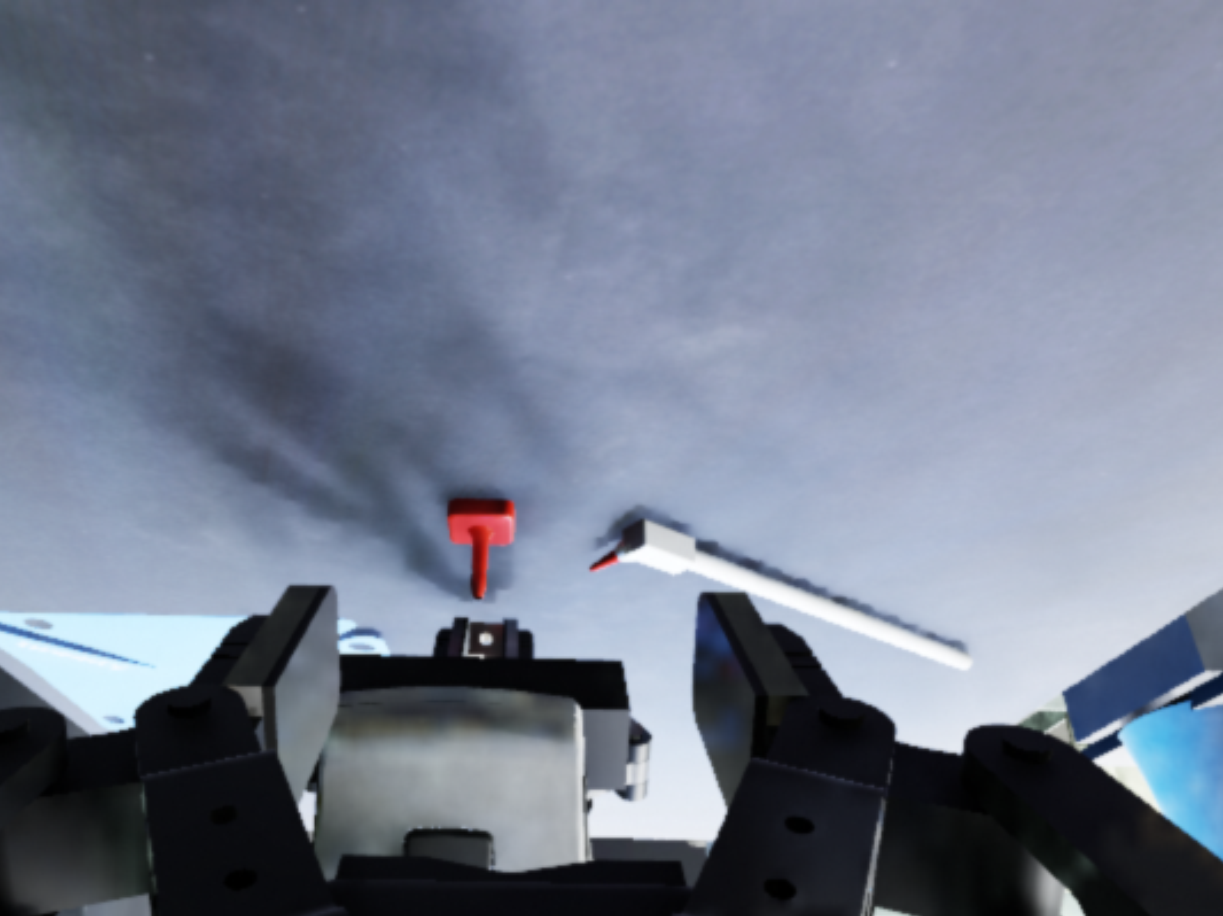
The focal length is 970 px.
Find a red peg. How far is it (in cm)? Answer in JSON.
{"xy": [473, 522], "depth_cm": 37.1}
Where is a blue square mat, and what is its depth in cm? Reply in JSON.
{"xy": [88, 687], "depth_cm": 57.9}
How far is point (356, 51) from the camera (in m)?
0.207
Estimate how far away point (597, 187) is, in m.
0.238
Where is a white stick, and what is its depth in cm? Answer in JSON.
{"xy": [682, 552], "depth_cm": 38.6}
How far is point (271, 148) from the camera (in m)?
0.230
